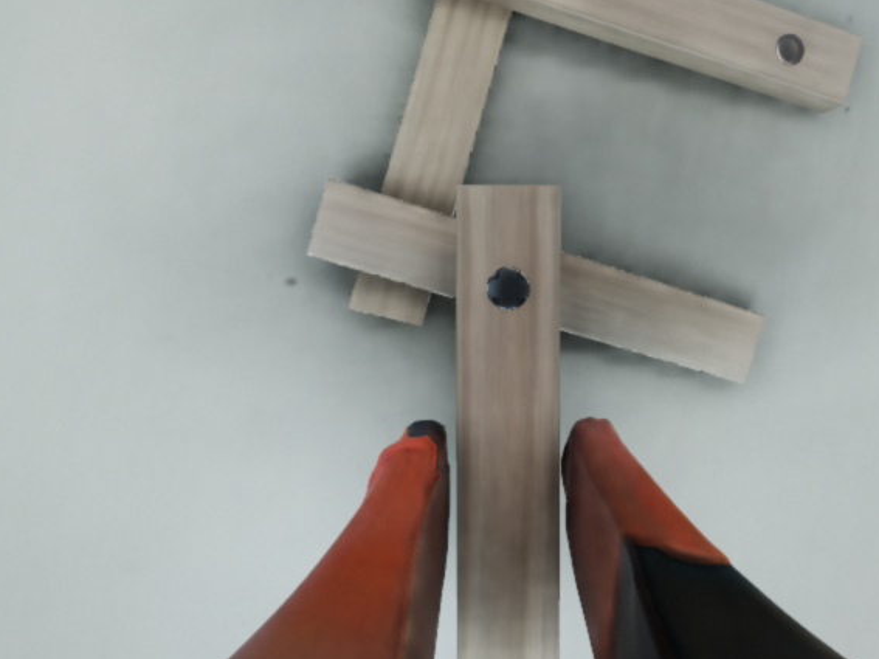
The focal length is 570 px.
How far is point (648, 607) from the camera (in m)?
0.059
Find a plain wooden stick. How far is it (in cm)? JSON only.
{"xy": [648, 327], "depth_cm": 13.5}
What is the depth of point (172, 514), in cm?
14.1
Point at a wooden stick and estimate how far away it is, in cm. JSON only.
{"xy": [492, 541], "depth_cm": 10.0}
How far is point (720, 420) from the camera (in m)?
0.147
